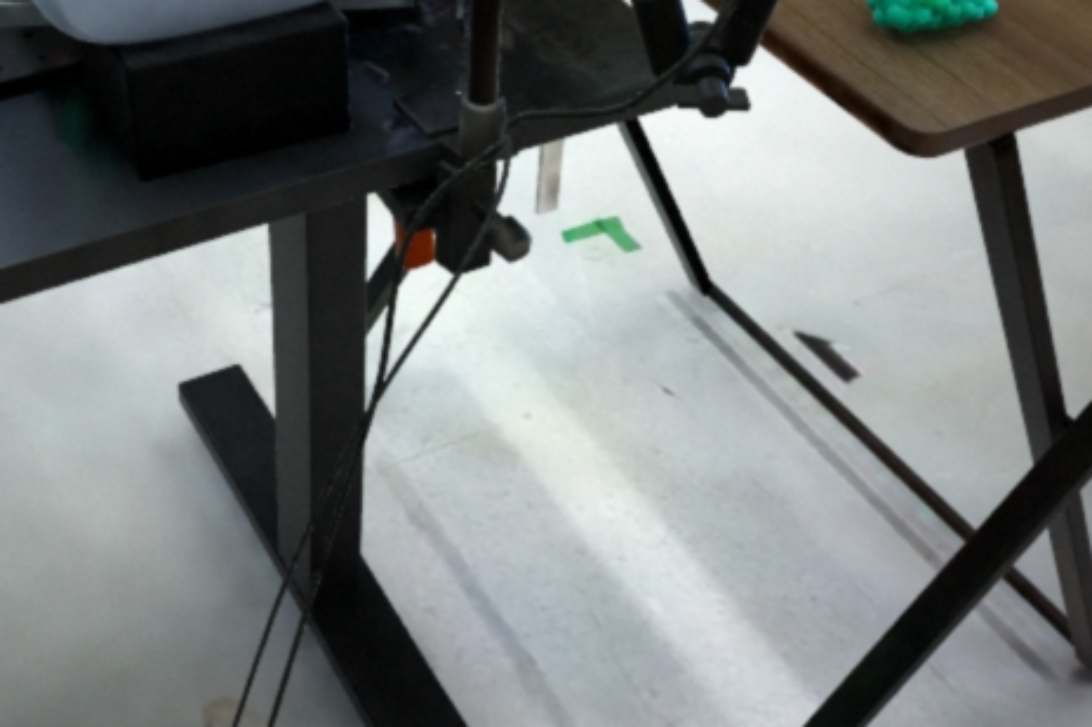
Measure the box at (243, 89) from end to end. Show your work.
Real size ~ 12.8 cm
Endpoints: (101, 113), (348, 72)
Size in pixels = sqrt((348 - 101)**2 + (113 - 72)**2) = 250 px
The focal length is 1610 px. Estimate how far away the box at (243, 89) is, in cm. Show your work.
Depth = focal length * real size / size in pixels = 1610 * 12.8 / 250 = 82.4 cm
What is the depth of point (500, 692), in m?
1.427
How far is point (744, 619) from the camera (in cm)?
148.9
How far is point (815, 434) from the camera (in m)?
1.675
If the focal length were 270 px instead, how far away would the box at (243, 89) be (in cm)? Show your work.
Depth = focal length * real size / size in pixels = 270 * 12.8 / 250 = 13.8 cm
